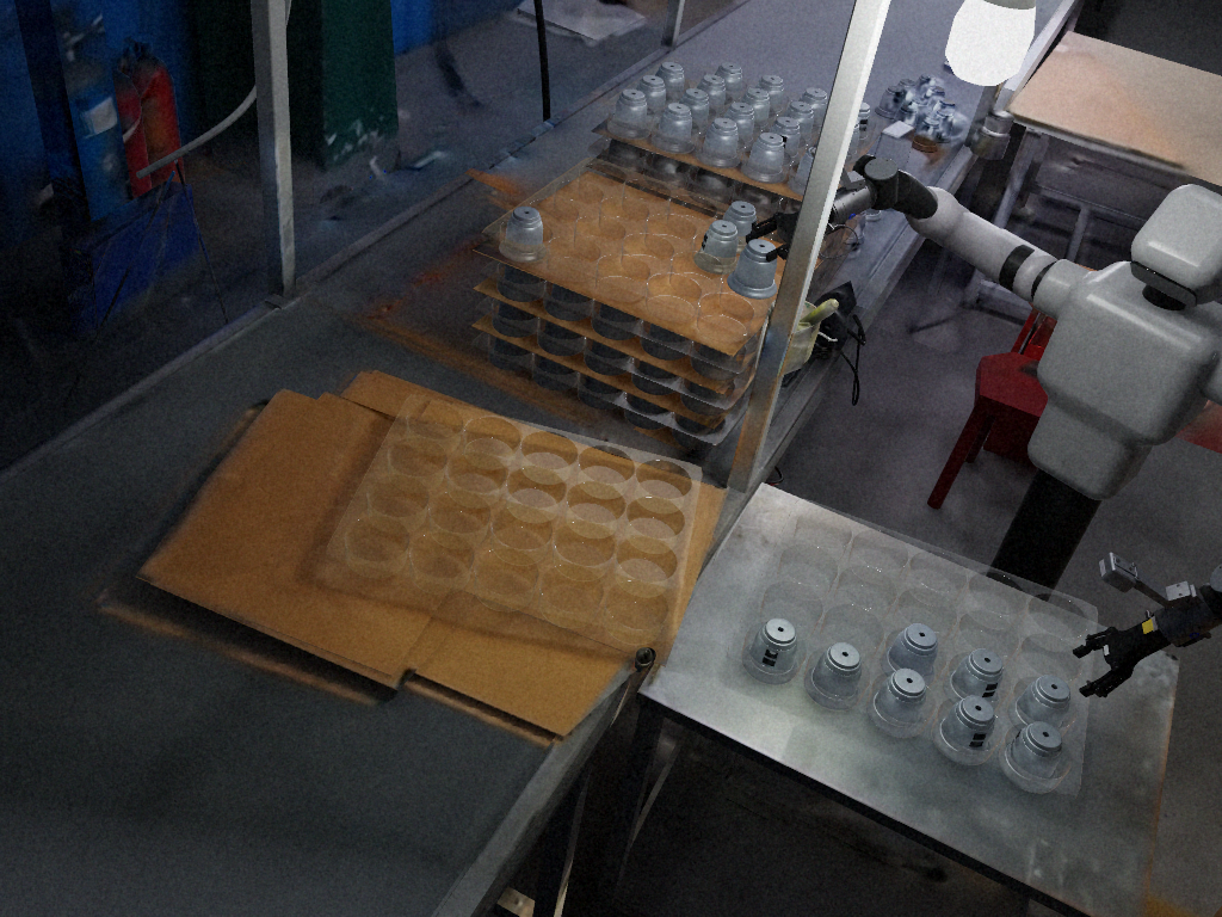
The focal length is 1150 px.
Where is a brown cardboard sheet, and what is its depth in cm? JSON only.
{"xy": [548, 697], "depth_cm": 170.9}
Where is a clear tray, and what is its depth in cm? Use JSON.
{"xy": [461, 511], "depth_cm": 196.0}
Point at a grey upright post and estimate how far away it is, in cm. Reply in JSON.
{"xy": [822, 184], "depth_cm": 174.7}
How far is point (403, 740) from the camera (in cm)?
163.0
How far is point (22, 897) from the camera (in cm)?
138.4
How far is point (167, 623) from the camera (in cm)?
172.9
